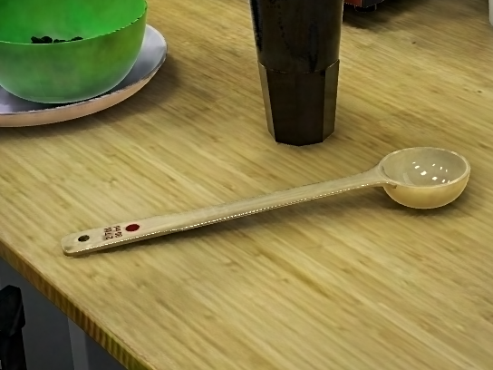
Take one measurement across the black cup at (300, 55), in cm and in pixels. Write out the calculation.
True size ≈ 6.5 cm
Endpoints: (256, 52), (338, 58)
Size in pixels = √((338 − 256)² + (58 − 52)²) = 82 px
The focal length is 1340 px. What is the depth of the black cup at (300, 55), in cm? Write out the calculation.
Depth = focal length × true size / size in pixels = 1340 × 6.5 / 82 = 106.2 cm
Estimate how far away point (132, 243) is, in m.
0.945
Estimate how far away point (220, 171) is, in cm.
104.0
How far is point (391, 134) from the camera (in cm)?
108.9
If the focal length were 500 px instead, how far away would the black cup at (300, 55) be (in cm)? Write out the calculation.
Depth = focal length × true size / size in pixels = 500 × 6.5 / 82 = 39.6 cm
